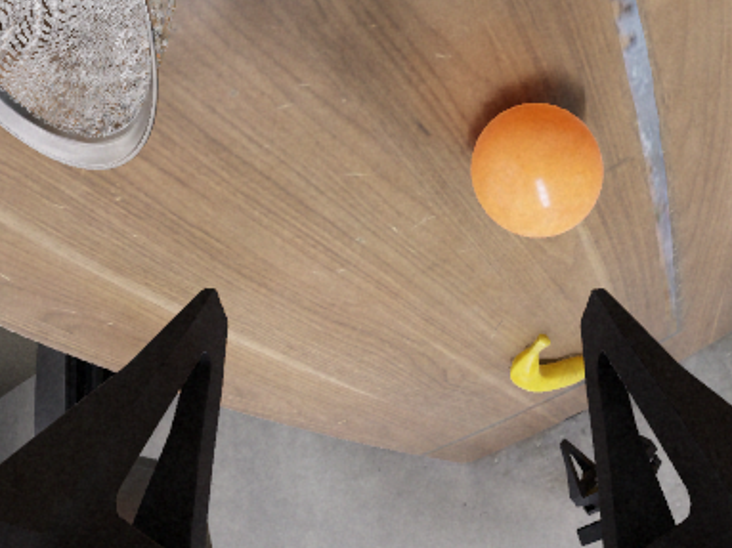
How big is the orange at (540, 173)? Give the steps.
Real size ≈ 7.2 cm
Endpoints: (489, 122), (584, 217)
Size in pixels = √((584 − 489)² + (217 − 122)²) = 134 px
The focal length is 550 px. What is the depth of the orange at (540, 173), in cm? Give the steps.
Distance = focal length × real size / size in pixels = 550 × 7.2 / 134 = 29.6 cm
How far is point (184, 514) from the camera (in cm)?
10.2
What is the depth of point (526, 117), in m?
0.28
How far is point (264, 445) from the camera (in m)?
1.30
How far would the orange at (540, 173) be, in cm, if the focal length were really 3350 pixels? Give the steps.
Distance = focal length × real size / size in pixels = 3350 × 7.2 / 134 = 180.0 cm
